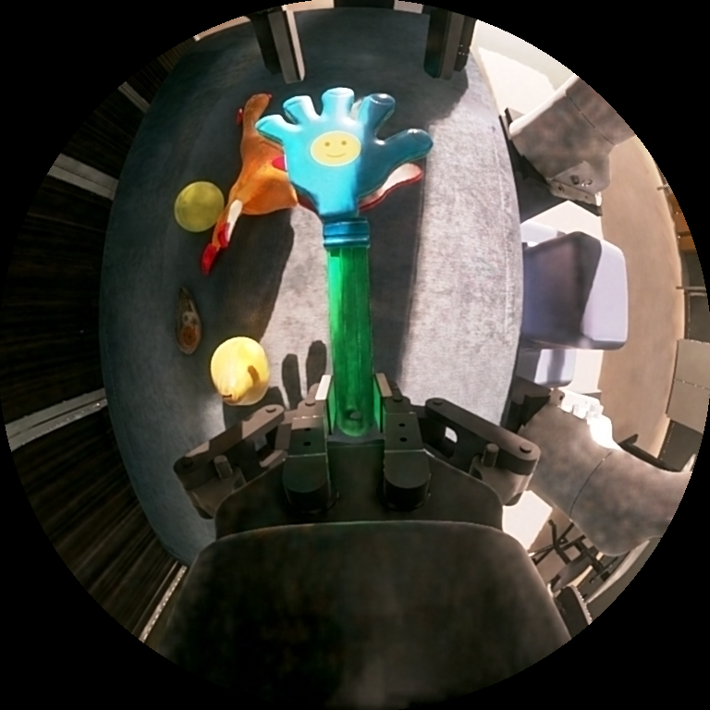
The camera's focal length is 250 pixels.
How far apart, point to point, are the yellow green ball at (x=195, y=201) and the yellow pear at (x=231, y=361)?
0.191 m

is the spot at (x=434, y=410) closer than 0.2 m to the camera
yes

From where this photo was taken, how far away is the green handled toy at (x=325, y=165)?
0.123 m

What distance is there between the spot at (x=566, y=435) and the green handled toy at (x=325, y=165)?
0.382 m

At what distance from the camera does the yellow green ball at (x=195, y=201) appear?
0.198 m

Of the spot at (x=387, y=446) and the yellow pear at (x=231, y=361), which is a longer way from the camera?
the yellow pear at (x=231, y=361)

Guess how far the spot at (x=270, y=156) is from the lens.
0.190 m

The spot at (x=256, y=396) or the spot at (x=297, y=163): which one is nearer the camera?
the spot at (x=297, y=163)

